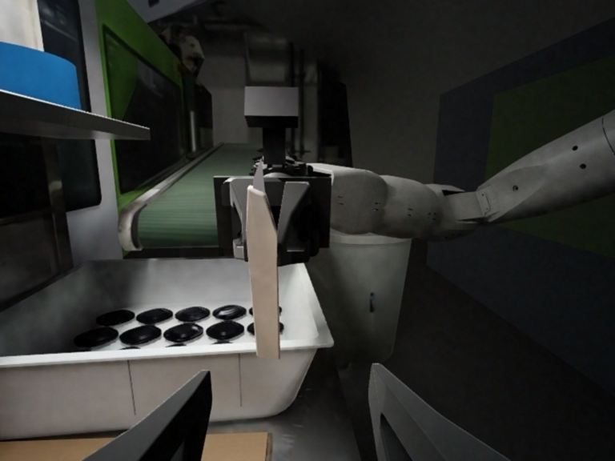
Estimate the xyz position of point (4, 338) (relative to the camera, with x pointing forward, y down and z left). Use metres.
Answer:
(0.448, 0.150, 0.418)

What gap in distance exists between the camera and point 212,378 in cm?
38.5

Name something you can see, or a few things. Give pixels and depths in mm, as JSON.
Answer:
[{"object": "black disc", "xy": [106, 318], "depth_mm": 629}]

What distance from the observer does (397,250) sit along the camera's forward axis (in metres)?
1.59

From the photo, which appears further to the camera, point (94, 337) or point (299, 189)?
point (94, 337)

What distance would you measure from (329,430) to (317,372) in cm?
11.2

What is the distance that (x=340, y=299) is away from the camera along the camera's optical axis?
1627 millimetres

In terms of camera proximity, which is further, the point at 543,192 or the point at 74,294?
the point at 74,294

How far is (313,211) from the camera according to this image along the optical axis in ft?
0.95

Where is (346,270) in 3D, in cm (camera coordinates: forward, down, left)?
(157.4, 19.6, -18.8)

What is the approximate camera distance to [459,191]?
0.65 meters

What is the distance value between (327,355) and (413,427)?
0.50m

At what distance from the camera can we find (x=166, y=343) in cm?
56.8

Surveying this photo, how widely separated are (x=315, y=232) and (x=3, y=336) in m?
0.48

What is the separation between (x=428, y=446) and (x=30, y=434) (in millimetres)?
499

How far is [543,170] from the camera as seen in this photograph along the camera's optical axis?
51.9 centimetres

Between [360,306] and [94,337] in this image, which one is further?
[360,306]

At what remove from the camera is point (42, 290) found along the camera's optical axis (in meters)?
0.54
